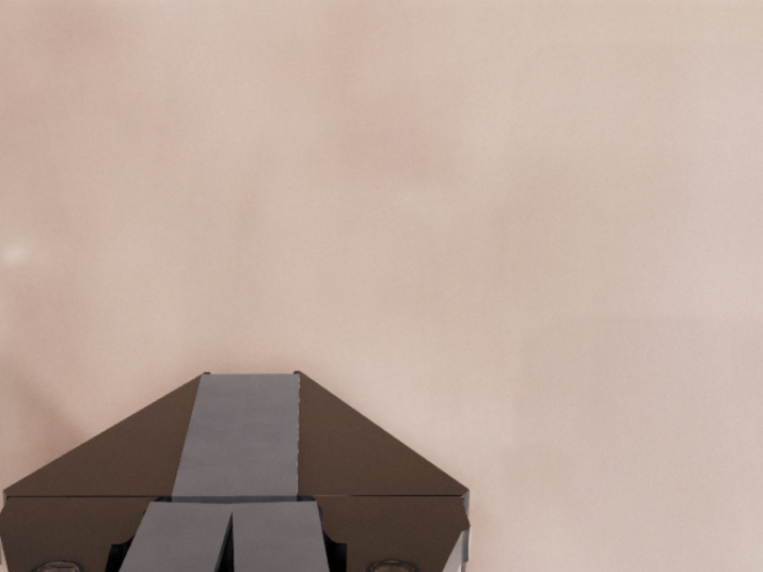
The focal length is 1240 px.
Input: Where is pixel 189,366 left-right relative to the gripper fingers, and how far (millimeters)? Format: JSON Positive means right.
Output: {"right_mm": -10}
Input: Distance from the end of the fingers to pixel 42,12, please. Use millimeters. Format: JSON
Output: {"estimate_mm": 83}
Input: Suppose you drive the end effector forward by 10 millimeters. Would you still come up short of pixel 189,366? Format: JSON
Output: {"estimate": true}
